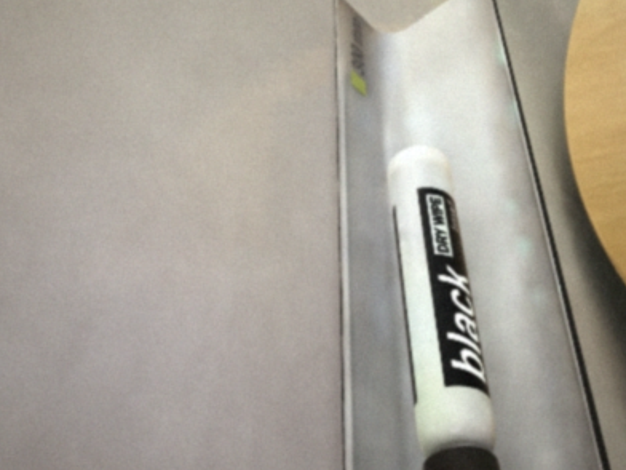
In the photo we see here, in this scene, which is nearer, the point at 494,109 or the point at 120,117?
the point at 120,117

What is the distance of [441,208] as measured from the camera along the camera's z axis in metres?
0.21

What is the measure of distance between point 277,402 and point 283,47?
0.442 ft

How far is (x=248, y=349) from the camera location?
0.20m

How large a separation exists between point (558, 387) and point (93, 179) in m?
0.13

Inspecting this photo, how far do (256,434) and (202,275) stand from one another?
0.04m

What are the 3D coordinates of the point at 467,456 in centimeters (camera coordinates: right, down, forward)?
(3.1, 4.4, 15.8)

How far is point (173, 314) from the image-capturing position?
0.597 feet

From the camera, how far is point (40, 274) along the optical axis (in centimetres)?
15.9

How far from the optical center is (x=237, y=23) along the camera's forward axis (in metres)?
0.26

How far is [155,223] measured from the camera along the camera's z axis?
190 millimetres

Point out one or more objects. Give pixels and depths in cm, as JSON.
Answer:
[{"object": "white marker", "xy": [457, 381], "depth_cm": 17.1}]

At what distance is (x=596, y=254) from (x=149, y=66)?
1.419ft

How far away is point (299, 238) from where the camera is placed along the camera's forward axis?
23.4cm

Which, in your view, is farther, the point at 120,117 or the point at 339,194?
the point at 339,194

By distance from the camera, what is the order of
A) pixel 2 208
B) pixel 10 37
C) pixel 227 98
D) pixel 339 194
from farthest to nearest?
pixel 339 194 → pixel 227 98 → pixel 10 37 → pixel 2 208

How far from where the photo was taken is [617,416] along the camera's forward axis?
446 millimetres

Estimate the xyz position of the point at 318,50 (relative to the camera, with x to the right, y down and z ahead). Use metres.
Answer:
(0.002, -0.070, 0.299)
